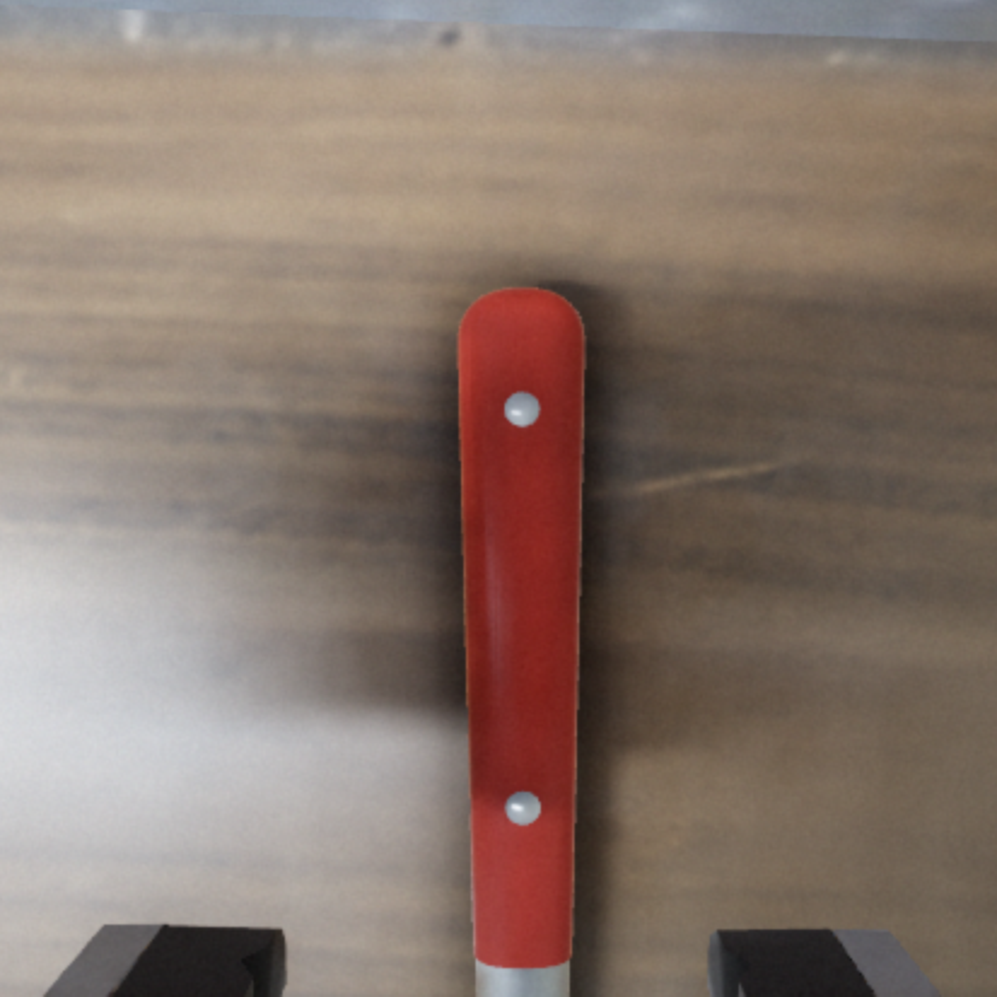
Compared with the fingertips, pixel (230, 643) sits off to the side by 3.7 centimeters to the left.
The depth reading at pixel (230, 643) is 13.2 centimeters.
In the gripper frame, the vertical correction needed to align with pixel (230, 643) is 2.1 centimeters up.
